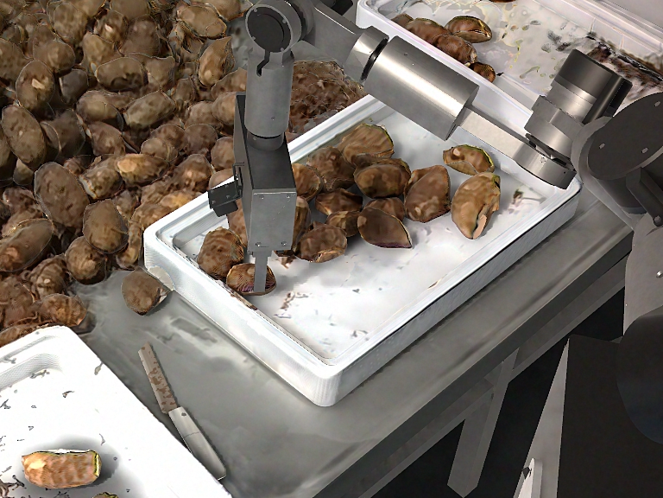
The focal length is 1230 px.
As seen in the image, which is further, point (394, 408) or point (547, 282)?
point (547, 282)

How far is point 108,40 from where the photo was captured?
159.7 cm

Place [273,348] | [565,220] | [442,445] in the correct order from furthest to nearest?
[442,445] → [565,220] → [273,348]

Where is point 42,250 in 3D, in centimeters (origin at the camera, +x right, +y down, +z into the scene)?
(-31.9, 0.1, 135.5)

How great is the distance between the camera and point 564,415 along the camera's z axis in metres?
0.54

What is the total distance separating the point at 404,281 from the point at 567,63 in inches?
15.42

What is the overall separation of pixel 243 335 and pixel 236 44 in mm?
567

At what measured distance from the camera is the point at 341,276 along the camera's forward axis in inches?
55.12

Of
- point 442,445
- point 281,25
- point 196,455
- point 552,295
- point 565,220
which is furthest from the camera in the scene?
point 442,445

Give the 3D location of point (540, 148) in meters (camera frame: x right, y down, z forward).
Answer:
(0.188, -0.090, 1.100)

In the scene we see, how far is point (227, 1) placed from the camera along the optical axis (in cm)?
175.2

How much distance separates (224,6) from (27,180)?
0.47 meters

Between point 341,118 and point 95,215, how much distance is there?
14.22 inches

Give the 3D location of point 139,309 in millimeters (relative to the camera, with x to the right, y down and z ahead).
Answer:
(-209, 66, 1336)

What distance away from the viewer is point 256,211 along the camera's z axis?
118.2 cm

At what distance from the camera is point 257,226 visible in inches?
47.12

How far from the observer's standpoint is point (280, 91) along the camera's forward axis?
1.16 metres

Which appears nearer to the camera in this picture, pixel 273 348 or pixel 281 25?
pixel 281 25

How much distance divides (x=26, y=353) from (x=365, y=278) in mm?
387

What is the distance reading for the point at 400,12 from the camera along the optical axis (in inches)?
71.26

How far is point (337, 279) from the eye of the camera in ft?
4.58

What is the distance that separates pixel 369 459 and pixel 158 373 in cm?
23.8
